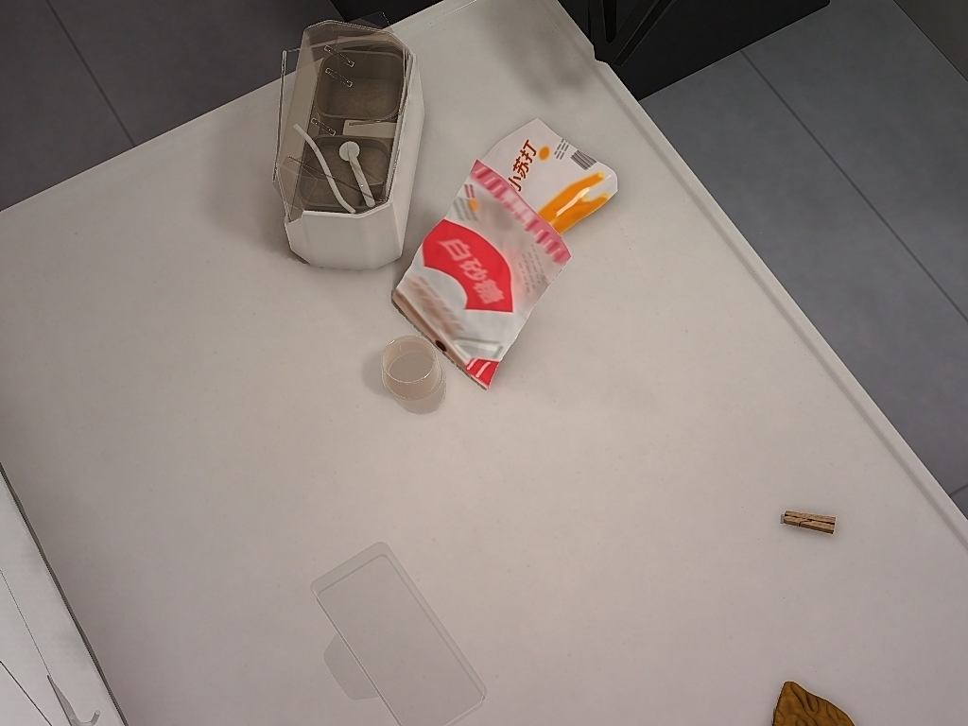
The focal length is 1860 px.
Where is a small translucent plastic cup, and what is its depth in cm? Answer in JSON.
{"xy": [407, 381], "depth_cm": 140.5}
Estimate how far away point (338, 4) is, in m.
2.654
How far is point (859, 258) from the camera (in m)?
2.433
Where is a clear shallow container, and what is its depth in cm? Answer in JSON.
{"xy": [394, 666], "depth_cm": 132.2}
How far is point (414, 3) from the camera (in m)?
2.294
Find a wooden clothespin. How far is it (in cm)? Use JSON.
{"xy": [813, 520], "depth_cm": 135.7}
